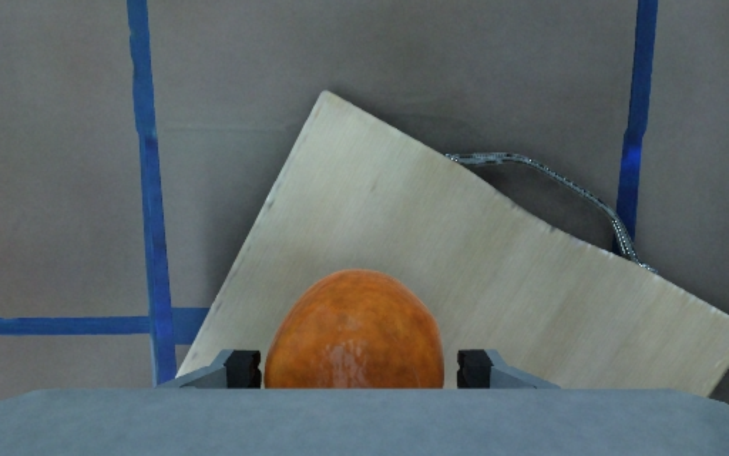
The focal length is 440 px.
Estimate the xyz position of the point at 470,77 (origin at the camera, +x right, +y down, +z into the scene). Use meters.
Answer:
(0.052, -0.073, 0.215)

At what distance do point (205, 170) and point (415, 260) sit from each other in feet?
0.37

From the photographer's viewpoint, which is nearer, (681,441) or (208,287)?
(681,441)

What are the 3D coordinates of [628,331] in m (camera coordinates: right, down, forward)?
(0.129, 0.051, 0.217)

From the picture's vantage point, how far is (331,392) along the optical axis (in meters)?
0.12

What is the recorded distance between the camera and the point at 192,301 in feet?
0.76

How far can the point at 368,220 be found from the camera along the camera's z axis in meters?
0.21

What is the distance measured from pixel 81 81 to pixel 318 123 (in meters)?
0.12

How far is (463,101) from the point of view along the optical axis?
217 mm

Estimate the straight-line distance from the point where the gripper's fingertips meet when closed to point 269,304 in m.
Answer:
0.06

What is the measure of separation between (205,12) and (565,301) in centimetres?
22.2

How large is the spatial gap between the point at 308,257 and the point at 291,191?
0.03 m

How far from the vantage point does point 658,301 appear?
0.704ft

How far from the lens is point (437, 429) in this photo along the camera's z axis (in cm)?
10.6

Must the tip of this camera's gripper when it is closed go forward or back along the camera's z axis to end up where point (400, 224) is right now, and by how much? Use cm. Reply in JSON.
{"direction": "forward", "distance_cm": 3.1}

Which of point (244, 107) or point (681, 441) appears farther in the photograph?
point (244, 107)

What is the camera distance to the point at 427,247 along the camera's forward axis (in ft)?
0.69

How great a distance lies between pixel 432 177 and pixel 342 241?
0.05m

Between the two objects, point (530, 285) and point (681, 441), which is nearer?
point (681, 441)

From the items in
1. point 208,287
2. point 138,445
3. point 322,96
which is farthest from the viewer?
point 208,287

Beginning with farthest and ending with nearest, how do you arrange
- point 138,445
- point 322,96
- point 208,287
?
1. point 208,287
2. point 322,96
3. point 138,445

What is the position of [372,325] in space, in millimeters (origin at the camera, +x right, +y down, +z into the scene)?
(3, 33, 149)

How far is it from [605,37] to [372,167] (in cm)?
12.9

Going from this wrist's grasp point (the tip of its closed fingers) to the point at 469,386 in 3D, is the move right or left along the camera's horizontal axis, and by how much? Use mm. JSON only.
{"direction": "right", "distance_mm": 41}

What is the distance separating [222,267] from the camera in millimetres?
230

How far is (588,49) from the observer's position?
0.699 ft

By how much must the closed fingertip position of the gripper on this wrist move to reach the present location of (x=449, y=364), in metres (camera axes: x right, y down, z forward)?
(0.044, 0.012, 0.041)
